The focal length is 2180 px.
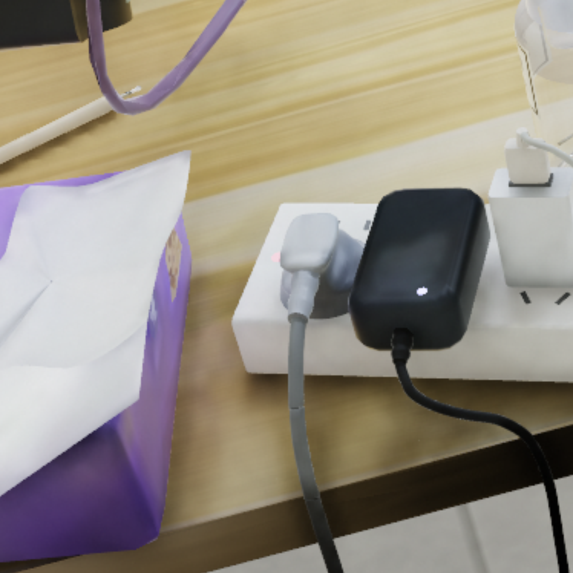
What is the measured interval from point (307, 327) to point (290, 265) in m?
0.03

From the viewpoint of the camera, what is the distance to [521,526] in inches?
69.07

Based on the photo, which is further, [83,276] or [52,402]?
[83,276]

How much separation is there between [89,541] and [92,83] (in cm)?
30.1

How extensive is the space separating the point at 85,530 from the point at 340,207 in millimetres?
169

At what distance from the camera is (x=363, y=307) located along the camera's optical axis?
2.459ft

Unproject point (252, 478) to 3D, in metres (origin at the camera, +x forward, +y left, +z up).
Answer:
(0.782, 0.012, -0.069)

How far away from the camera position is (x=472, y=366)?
30.97 inches

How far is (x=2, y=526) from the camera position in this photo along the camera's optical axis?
29.97 inches

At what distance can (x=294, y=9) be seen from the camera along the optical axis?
1012 millimetres

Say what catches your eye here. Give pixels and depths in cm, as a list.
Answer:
- black power adapter (406, 261): 76.0 cm
- purple tissue pack (9, 350): 75.7 cm
- white phone charger plug (523, 193): 75.6 cm

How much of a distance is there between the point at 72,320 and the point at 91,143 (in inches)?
8.75

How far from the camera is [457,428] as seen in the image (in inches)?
30.62

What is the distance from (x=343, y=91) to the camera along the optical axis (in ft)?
3.13

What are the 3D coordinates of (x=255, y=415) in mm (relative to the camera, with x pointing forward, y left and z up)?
(807, 12, -48)

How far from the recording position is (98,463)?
73.9 cm
